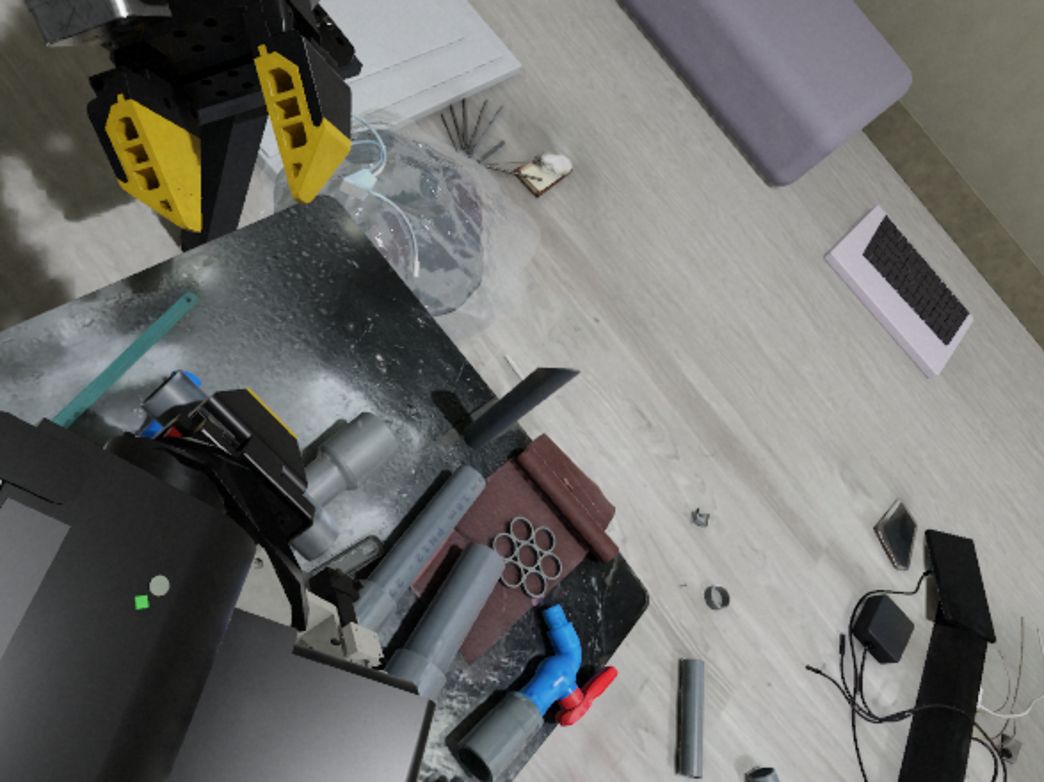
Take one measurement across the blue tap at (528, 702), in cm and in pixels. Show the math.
Physical size ≈ 12.5 cm
Opposite edges: (469, 771), (579, 644)
Apparent size = √((579 - 469)² + (771 - 644)²) = 168 px
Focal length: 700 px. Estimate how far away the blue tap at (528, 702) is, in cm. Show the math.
Depth = focal length × physical size / apparent size = 700 × 12.5 / 168 = 52.1 cm
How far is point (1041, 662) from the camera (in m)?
1.273
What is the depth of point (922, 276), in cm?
153.6
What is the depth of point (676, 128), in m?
1.392
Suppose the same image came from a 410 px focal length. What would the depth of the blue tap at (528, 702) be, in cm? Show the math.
Depth = focal length × physical size / apparent size = 410 × 12.5 / 168 = 30.5 cm
